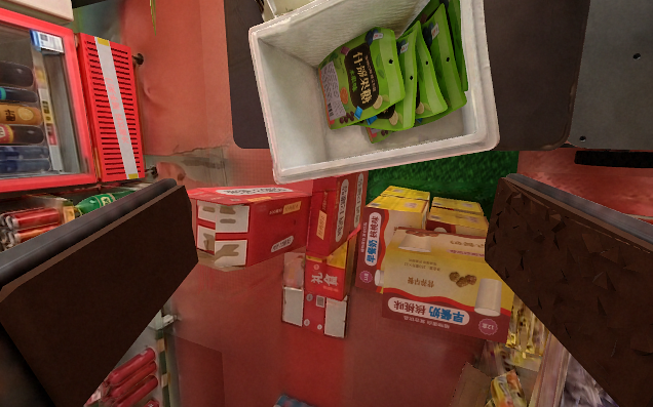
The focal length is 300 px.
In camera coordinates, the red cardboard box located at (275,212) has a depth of 81.4 centimeters.
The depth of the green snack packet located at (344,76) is 46.1 centimeters.
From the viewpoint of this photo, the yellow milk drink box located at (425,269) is 67.4 centimeters away.
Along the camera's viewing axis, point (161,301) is 7.0 centimeters out.
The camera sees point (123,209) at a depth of 6.2 centimeters.
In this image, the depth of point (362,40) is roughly 42.7 centimeters.
